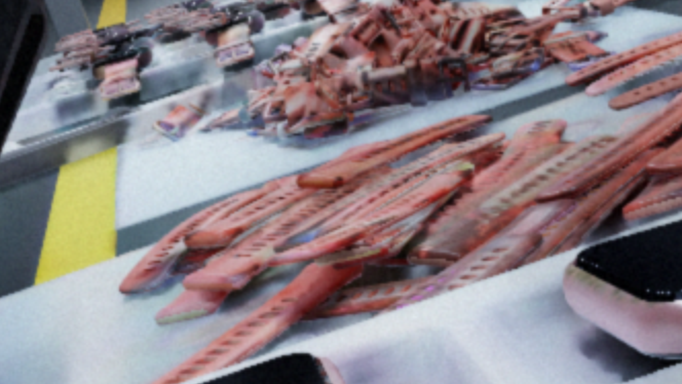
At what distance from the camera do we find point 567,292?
0.815 feet

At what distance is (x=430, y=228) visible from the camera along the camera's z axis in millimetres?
465

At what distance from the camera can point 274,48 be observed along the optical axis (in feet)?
3.019

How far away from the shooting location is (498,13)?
2.656ft

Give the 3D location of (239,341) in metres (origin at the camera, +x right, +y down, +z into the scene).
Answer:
(-0.027, 0.040, 0.419)

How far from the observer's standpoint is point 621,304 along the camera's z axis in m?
0.226

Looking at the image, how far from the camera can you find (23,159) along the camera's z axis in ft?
2.775

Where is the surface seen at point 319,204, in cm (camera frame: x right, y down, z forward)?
(-0.7, 0.4, 53.2)

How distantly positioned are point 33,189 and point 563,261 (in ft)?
1.869

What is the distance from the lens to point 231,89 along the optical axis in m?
0.881

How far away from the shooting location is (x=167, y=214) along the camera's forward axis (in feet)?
2.103

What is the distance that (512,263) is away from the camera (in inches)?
15.27

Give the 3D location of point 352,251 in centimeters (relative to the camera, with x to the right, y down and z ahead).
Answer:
(0.3, 1.6, 42.7)
